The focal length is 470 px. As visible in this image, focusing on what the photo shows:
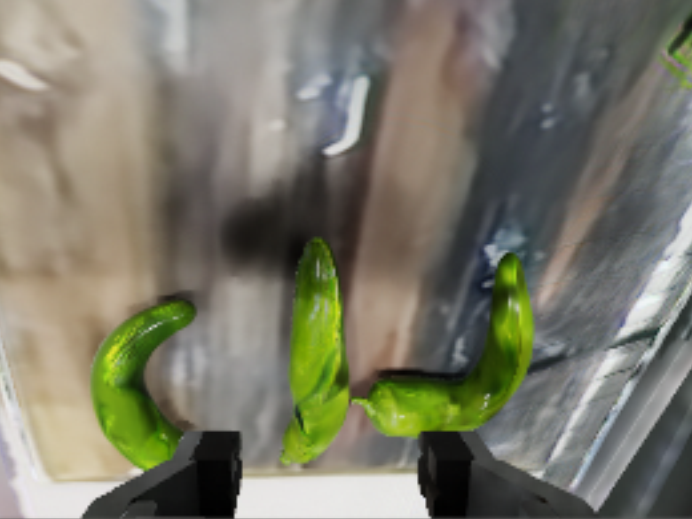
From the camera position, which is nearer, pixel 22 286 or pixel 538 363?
pixel 22 286

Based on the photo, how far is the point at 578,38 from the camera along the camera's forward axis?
250 mm

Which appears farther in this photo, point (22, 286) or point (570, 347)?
point (570, 347)

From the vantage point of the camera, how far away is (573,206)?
0.968 feet

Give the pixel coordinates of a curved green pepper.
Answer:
(512,315)

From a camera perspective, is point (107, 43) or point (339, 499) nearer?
point (107, 43)

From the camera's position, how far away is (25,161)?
0.216 m

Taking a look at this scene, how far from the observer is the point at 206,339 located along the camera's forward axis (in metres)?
0.283

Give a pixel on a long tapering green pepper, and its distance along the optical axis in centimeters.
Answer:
(310, 357), 25.8 centimeters

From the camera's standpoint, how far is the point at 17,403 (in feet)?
0.935

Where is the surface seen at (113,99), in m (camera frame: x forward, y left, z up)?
(0.213, 0.109, 0.072)

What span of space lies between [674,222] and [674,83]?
3.33 inches

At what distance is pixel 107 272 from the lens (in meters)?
0.249

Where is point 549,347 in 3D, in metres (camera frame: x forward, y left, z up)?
(0.345, -0.142, -0.065)

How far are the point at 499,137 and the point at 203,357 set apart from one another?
0.705 ft

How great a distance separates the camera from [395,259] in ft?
0.936

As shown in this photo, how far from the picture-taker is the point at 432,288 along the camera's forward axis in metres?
0.301

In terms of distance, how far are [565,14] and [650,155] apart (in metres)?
0.100

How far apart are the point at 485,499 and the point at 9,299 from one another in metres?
0.261

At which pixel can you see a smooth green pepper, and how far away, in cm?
(131, 347), 24.1 cm
